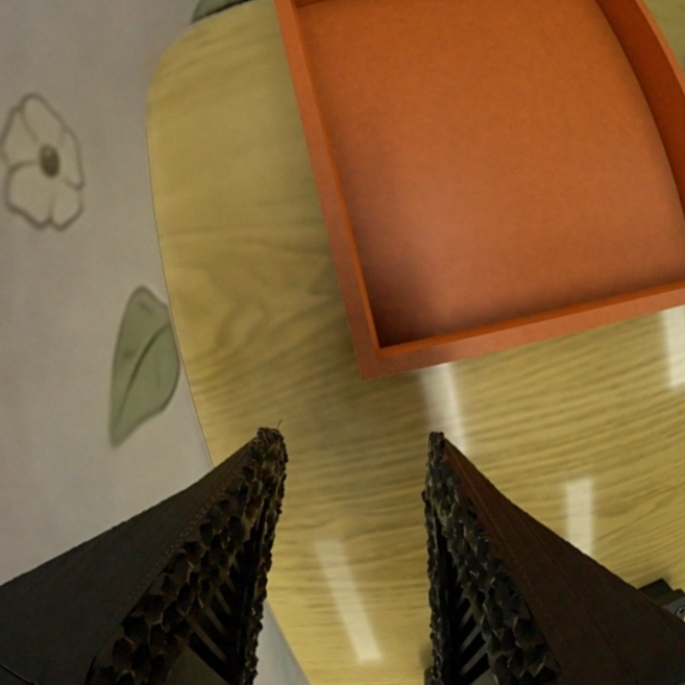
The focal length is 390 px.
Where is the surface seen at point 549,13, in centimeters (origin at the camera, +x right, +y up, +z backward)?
(12.4, 20.6, -15.9)

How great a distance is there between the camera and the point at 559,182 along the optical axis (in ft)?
0.565

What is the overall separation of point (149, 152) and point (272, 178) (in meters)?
0.087

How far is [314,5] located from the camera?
0.178 m

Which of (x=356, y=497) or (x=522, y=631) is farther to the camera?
(x=356, y=497)

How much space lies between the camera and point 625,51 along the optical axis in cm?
15.3

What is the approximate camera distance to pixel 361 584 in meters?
0.213

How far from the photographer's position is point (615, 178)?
0.547 feet

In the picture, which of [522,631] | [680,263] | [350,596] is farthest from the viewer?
[350,596]

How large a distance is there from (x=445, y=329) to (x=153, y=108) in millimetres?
224

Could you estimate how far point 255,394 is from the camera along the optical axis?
0.684ft

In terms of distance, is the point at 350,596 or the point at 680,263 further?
the point at 350,596

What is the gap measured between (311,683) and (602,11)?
53.3cm

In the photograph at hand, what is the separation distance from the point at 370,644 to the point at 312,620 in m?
0.046

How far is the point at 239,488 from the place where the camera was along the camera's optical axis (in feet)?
0.216

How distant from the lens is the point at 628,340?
7.04 inches

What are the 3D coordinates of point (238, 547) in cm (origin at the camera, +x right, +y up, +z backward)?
(-1.9, -3.7, -6.4)
